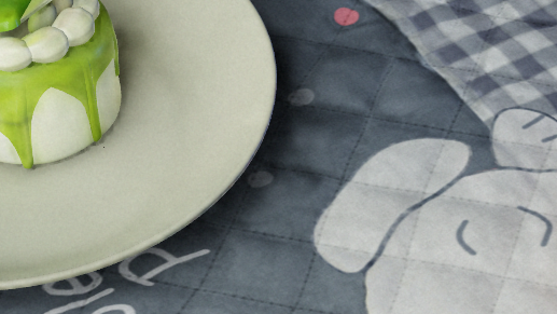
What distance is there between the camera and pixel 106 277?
1.047m

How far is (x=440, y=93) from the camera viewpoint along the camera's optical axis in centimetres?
110.6

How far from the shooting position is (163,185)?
3.513 ft

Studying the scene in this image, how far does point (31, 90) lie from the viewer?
105.8cm

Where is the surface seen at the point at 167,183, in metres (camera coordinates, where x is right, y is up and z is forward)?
(-0.039, -0.009, 1.071)

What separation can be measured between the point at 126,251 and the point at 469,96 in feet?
0.520

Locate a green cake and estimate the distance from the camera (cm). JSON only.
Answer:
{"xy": [7, 81], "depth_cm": 105.7}

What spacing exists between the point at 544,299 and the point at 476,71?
0.390 feet

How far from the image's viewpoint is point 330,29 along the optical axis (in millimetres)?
1135

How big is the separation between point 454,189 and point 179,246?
9.9cm

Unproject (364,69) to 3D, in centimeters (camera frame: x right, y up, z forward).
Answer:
(3.1, 3.2, 111.8)

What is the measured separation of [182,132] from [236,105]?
0.89 inches

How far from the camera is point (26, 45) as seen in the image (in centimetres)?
105.3

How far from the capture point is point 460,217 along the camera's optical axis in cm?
105.9

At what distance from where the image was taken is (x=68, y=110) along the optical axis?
3.513 feet
